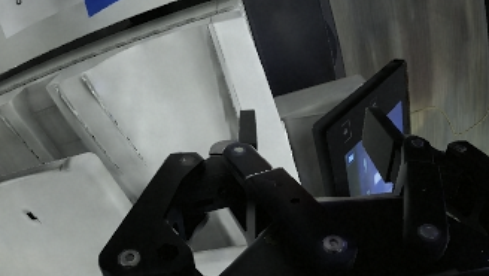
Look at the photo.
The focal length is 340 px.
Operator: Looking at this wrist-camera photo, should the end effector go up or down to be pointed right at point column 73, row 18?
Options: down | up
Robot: up
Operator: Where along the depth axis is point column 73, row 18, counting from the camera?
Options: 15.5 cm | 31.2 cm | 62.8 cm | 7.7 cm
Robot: 31.2 cm
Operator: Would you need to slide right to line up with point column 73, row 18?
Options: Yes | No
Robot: No
